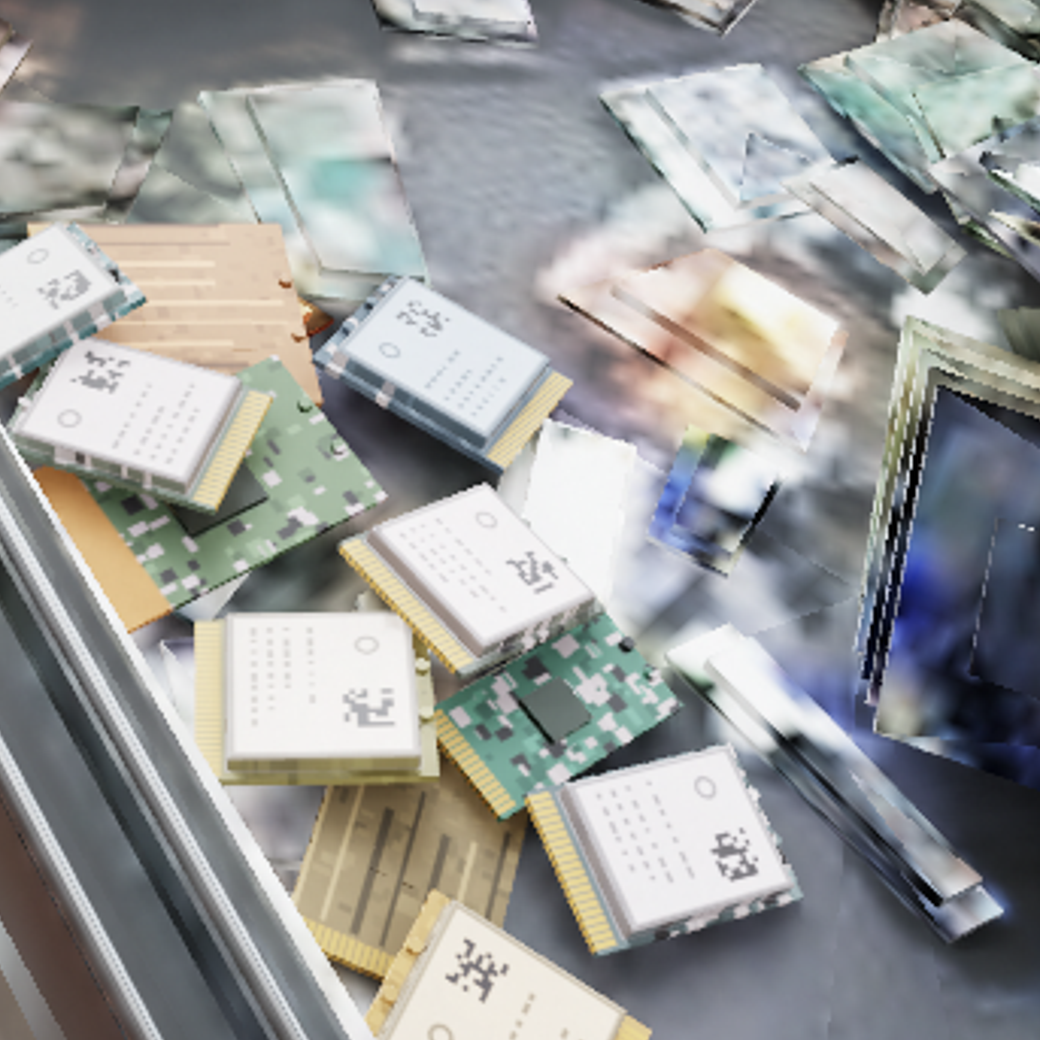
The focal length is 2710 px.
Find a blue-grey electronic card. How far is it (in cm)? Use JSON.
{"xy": [507, 383], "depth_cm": 29.6}
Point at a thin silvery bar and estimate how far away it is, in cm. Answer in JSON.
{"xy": [823, 747], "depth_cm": 27.5}
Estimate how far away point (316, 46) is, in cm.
33.7
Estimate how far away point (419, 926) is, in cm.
24.9
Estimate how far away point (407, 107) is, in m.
0.33
